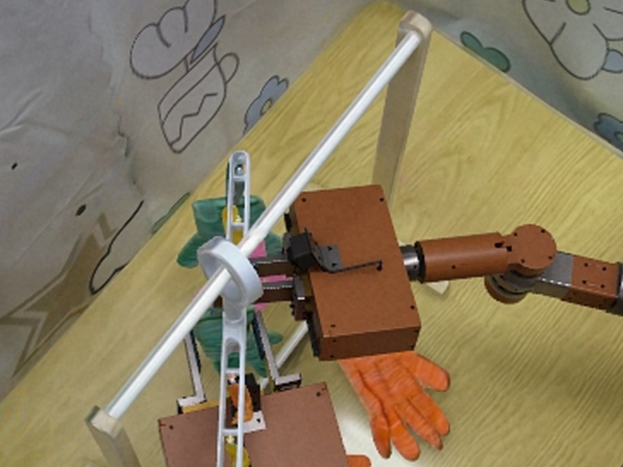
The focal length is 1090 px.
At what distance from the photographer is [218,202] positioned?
1.07m

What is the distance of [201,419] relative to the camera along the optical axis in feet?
3.21

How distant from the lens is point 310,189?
1355 millimetres

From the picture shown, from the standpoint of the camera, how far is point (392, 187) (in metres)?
1.19

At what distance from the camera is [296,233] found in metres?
0.99

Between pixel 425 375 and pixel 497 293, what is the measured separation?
231mm

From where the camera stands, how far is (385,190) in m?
1.21

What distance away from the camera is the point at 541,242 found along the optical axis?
3.350 feet

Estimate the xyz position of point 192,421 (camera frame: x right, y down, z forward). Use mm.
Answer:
(-107, 169, 975)

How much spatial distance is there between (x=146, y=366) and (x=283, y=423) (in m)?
0.21

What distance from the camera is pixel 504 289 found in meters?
1.07

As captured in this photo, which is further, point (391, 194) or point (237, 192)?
point (391, 194)

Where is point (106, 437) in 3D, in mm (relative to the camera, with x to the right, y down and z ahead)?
(-148, 147, 784)

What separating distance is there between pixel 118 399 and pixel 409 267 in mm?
313

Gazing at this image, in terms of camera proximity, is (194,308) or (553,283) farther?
(553,283)

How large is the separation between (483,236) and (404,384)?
317 mm

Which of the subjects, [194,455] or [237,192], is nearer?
[194,455]
